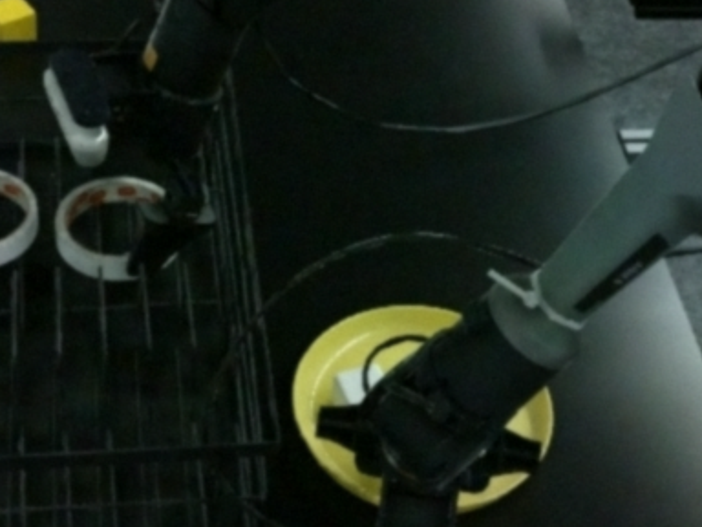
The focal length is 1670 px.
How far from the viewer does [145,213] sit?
1.135 meters

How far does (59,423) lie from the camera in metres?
1.152

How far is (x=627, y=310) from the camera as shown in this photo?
1295 mm

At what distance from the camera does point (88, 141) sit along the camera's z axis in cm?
108.3

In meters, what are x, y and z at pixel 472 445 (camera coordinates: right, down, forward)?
(0.065, 0.097, 0.895)

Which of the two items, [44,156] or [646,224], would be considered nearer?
[646,224]

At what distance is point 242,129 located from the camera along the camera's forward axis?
4.604 feet

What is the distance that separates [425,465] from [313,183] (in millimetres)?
496

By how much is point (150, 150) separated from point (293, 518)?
10.57 inches

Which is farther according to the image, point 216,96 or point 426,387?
point 216,96

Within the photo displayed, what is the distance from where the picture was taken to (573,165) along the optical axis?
1.410m

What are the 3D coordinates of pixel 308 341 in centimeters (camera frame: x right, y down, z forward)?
(-3.2, 5.8, 124.1)

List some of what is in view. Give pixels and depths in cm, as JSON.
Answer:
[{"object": "white tape roll", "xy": [127, 187], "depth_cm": 124.7}]

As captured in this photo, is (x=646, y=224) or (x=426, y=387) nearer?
(x=646, y=224)

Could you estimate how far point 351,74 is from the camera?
1469 millimetres

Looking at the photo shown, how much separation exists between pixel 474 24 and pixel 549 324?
0.726 m

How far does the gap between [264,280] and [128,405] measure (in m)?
0.166

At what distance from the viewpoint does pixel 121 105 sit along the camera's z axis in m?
1.115
